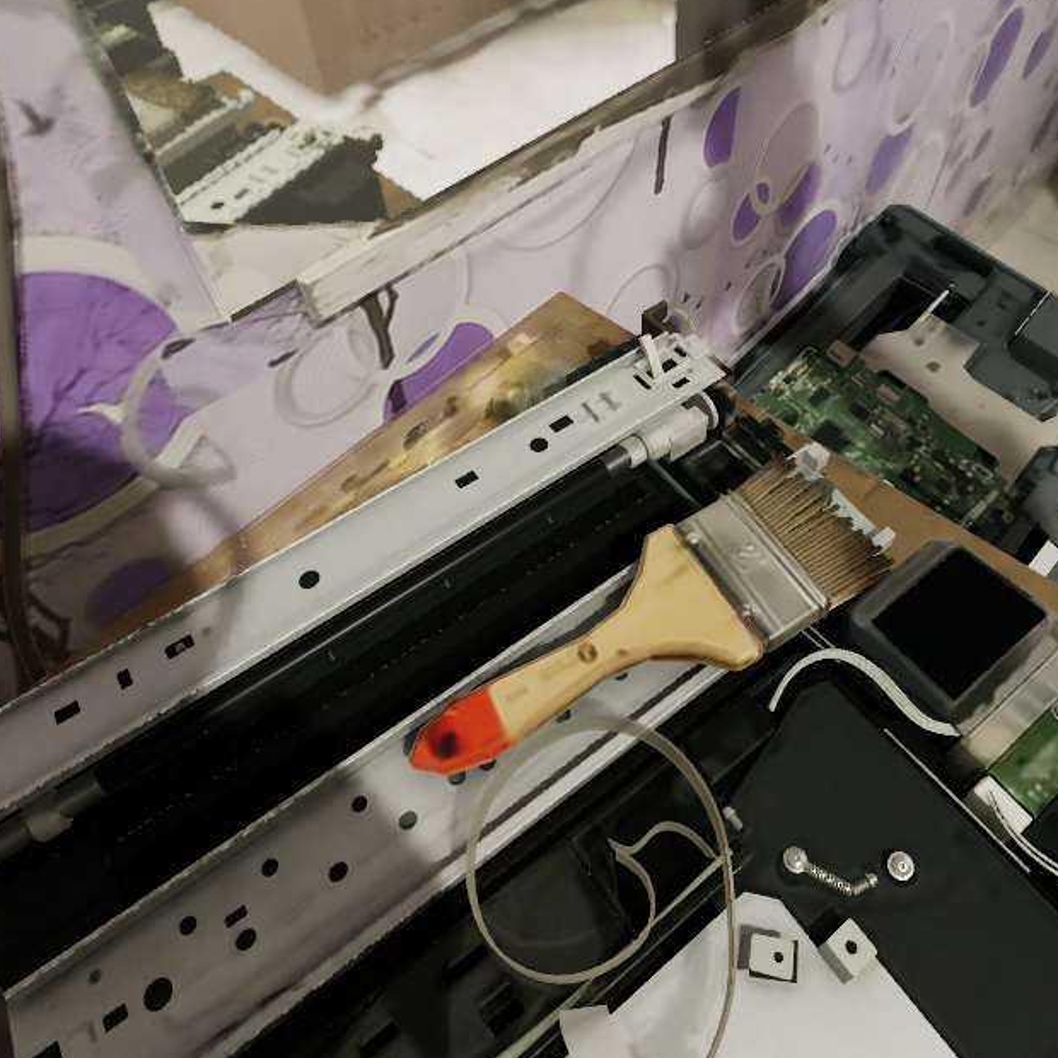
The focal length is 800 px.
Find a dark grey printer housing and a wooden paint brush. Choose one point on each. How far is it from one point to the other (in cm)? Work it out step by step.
Dark grey printer housing: at (941, 285), depth: about 85.8 cm
Wooden paint brush: at (753, 574), depth: about 30.5 cm
Gap across the image: about 37.8 cm
Depth gap = 85.8 - 30.5 = 55.3 cm
Distance = sqrt(gap across the image^2 + depth gap^2) = sqrt(37.8^2 + 55.3^2) = 67.0 cm
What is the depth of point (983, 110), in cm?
110.0
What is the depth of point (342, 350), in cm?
42.8
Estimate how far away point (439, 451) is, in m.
0.46
